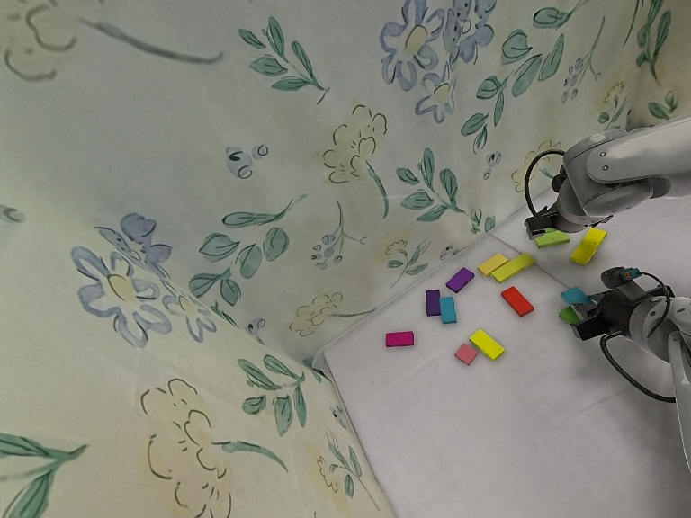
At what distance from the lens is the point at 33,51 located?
1.028 feet

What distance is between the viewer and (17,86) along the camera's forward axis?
0.32 meters

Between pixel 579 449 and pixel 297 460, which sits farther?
pixel 579 449

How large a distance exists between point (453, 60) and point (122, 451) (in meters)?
0.63

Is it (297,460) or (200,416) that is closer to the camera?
(200,416)

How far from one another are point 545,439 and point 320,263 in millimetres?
469

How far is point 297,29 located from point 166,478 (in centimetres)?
46.7

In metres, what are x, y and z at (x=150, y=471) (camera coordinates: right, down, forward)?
(-0.146, 0.159, 0.244)

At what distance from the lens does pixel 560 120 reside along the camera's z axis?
680 mm

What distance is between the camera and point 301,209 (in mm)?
530

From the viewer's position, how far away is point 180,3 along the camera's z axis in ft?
1.08

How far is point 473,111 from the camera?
587 millimetres

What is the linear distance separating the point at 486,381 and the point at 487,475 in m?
0.15

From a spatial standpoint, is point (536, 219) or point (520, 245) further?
point (520, 245)

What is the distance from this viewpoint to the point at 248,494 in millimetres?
325

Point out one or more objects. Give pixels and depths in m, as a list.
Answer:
- yellow block (492, 352): 0.619 m
- dark purple block (433, 303): 0.732 m
- flat purple block (461, 282): 0.737 m
- long yellow-green block (515, 269): 0.707 m

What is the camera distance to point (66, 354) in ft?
0.80

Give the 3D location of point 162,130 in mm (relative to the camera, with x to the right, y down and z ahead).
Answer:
(-217, -152, 387)
